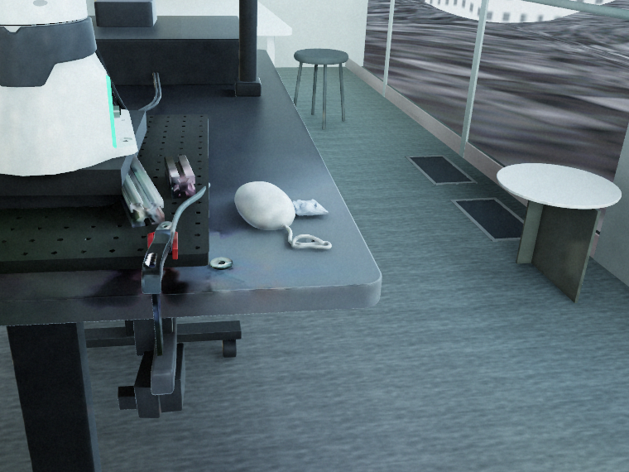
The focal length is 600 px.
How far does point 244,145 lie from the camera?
849 mm

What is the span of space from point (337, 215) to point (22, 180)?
324mm

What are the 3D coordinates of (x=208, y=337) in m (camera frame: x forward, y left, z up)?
(1.768, 0.309, -0.296)

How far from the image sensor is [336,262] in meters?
0.563

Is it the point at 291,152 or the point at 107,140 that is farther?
the point at 291,152

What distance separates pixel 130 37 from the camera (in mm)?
1115

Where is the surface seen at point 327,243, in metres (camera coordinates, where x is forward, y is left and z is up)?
(0.587, -0.012, -0.007)

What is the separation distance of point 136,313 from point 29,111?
0.225 m

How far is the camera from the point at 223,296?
512mm

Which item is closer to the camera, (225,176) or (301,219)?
(301,219)

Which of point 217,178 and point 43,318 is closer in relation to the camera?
point 43,318

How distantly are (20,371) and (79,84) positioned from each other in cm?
33.1

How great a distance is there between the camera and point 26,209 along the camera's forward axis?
604 millimetres

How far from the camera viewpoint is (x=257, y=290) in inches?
20.27

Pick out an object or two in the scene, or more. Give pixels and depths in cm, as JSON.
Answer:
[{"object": "white mouse", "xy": [274, 209], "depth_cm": 60.7}]

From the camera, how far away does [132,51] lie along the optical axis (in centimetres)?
110.9

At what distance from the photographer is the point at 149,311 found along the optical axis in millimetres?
507

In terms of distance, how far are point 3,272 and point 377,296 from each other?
33.0 centimetres
